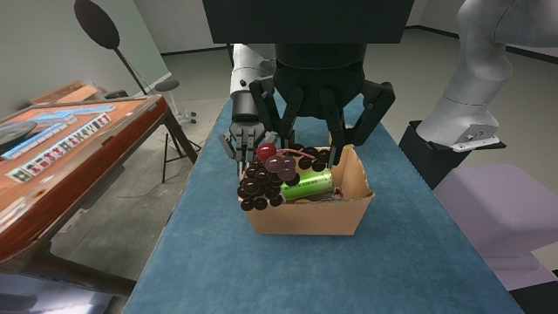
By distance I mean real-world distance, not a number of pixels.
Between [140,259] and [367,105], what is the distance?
1.562 m

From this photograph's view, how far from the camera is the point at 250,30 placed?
8.4 cm

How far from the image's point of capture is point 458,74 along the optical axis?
18.88 inches

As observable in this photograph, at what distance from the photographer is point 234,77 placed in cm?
34.8

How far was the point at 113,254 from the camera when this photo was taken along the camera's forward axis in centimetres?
116.8

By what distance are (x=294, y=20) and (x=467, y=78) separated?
2.119ft

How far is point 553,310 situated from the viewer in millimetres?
315

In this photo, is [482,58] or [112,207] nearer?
[482,58]

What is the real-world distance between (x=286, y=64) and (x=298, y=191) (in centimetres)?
31.1

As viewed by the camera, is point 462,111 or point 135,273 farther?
point 135,273

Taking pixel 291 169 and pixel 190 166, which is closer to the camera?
pixel 291 169

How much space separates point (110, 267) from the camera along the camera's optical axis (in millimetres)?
1110

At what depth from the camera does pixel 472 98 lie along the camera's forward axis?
0.470 m

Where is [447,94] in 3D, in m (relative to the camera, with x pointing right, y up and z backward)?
(0.505, 0.187, -0.514)

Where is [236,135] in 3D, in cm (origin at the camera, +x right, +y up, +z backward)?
(-8.7, 4.4, -35.5)

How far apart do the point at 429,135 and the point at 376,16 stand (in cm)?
70.2

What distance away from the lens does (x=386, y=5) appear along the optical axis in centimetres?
6.3
